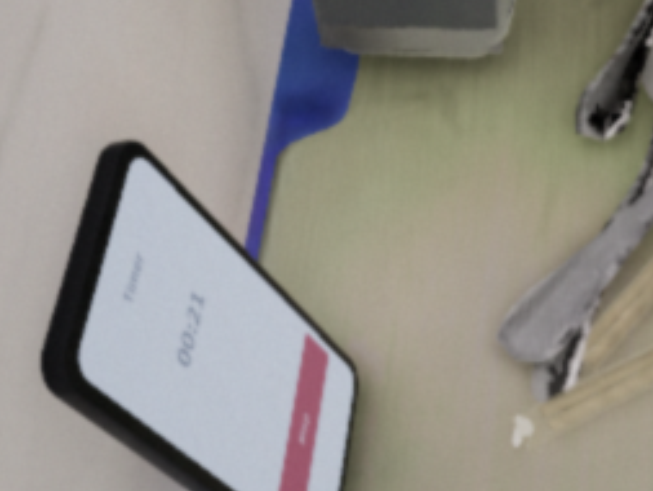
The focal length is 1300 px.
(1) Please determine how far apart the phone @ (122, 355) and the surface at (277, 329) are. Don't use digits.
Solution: eighty-seven millimetres
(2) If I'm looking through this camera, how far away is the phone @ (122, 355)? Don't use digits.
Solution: three hundred sixty-one millimetres
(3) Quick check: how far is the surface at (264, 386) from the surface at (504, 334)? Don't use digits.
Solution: one hundred ten millimetres
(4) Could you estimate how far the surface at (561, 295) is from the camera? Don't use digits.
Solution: four hundred ninety-six millimetres
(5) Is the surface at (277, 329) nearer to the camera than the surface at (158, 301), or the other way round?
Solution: the surface at (158, 301)
